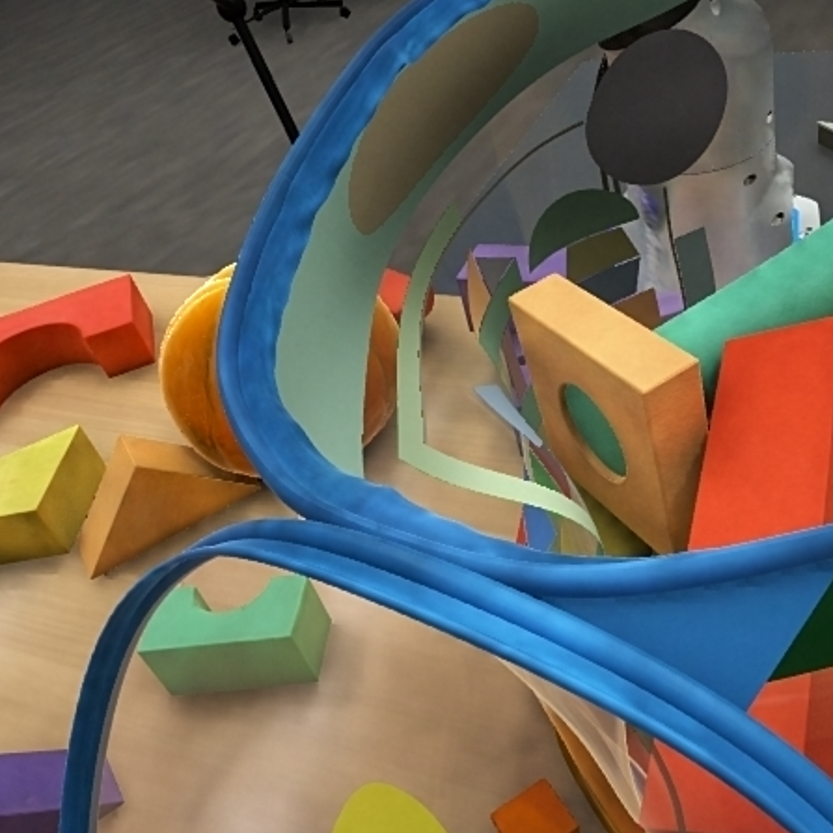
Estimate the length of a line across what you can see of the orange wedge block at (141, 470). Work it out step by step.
Physical size ≈ 6.4 cm
Opposite edges: (121, 434), (176, 534)
Size in the image = √((176 − 121)² + (534 − 434)²) = 114 px
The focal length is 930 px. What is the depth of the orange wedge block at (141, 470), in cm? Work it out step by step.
Distance = focal length × physical size / size in the image = 930 × 6.4 / 114 = 52.2 cm
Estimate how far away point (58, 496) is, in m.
0.537
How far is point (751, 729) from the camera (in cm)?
11.9
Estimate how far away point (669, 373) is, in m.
0.254
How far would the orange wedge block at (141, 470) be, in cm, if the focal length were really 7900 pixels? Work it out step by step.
Distance = focal length × physical size / size in the image = 7900 × 6.4 / 114 = 443.5 cm
